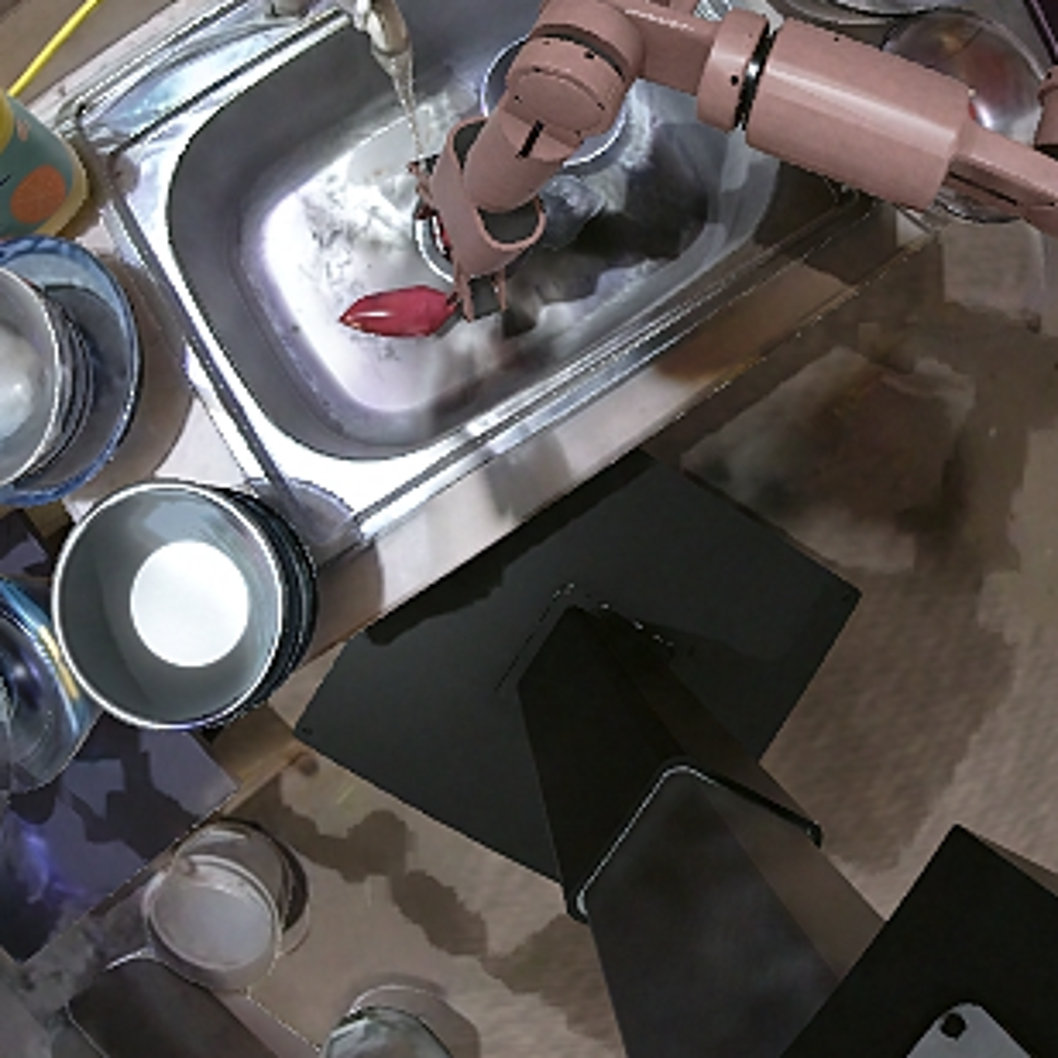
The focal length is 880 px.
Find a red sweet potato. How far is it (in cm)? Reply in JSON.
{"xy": [376, 310], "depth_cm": 73.1}
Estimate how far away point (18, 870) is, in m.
1.02
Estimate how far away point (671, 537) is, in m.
1.13
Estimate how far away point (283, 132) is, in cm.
71.0
